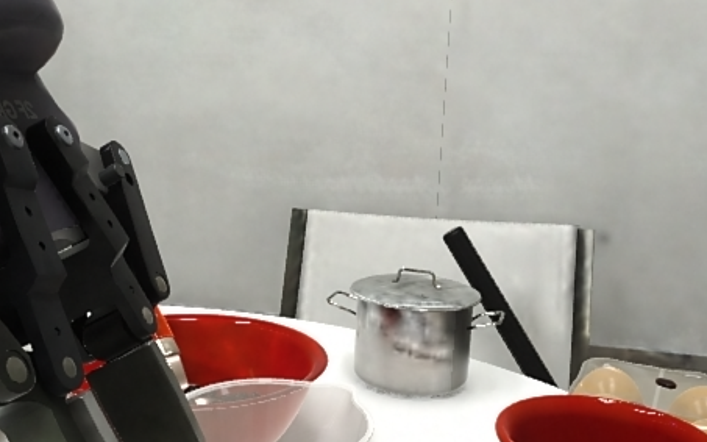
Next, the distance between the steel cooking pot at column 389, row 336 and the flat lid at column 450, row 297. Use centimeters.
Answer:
5.3 cm
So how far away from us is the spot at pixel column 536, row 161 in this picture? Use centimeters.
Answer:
120.4 cm
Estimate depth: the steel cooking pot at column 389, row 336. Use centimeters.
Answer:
55.4 cm
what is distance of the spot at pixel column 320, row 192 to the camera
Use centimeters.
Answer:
125.8 cm
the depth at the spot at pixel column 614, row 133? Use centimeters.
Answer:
118.2 cm
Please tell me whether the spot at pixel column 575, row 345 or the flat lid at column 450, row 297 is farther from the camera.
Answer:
the spot at pixel column 575, row 345
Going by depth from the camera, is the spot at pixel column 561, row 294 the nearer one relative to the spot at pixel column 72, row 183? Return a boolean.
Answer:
false
